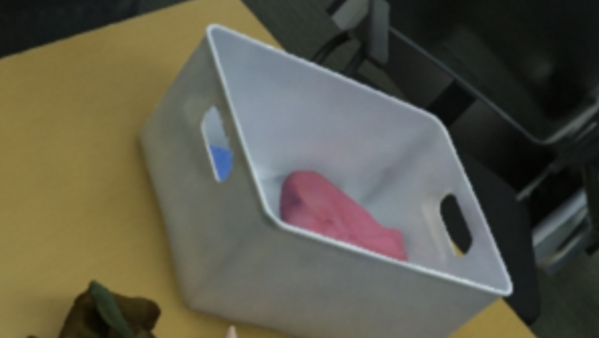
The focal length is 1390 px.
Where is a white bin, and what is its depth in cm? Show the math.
Location: (411, 161)
Endpoints: (140, 141), (510, 293)
Span in the image = √((510 - 140)² + (293 - 141)²) = 400 px
Physical span ≈ 45.7 cm
Distance from the camera = focal length · physical span / span in the image = 1390 · 45.7 / 400 = 158.8 cm
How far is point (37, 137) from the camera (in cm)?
145.6
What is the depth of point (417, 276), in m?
1.497
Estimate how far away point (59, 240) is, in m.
1.384
